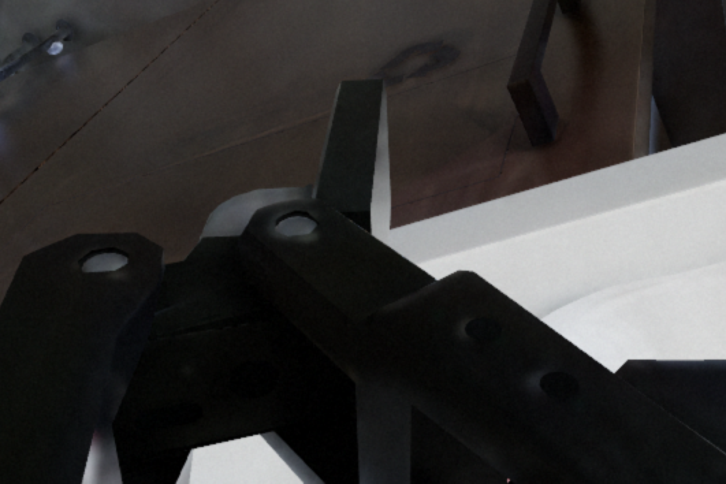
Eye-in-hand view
Up or down relative to the camera picture to get the arm pointing at the spot at pixel (614, 209)?
Answer: Down
Looking at this frame, how far are the fingertips from the spot at pixel (577, 88)?
Answer: 41.7 centimeters
What is the projected distance from the fingertips to the spot at pixel (614, 209) along the approach direction?
Answer: 21.7 centimeters
How far ahead along the tool axis is the spot at pixel (598, 313) from the TCP?
Answer: 21.3 centimeters
Estimate the vertical offset, in the gripper's own frame, from the end-effector axis to the spot at pixel (598, 313).
Answer: Down 19.5 centimeters
